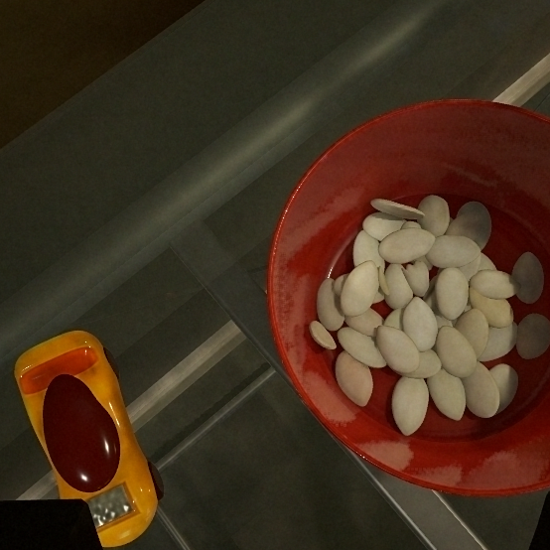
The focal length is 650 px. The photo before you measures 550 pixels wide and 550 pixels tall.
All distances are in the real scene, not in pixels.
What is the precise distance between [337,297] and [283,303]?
39mm

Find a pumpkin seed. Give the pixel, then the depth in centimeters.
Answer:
(478, 382), 22.2 centimeters

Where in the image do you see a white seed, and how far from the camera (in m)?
(449, 341), 0.224 m

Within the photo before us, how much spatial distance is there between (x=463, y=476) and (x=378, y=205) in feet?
0.32

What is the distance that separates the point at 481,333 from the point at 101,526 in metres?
0.14

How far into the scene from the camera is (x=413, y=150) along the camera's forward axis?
221 millimetres

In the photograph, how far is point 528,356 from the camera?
0.23 metres

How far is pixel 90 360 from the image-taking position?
220 mm

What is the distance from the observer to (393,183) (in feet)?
0.77

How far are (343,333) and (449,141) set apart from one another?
0.07 metres

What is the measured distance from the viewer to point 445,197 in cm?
24.3

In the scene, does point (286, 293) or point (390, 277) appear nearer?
point (286, 293)

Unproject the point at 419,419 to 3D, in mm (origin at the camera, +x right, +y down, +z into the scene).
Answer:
(49, 49, 222)

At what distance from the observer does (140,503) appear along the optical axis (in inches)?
8.22

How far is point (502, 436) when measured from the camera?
21.7 centimetres

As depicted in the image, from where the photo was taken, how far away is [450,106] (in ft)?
0.67

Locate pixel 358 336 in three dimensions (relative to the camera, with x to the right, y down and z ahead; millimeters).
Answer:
(30, 22, 230)

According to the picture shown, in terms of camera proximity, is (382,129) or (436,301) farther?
(436,301)
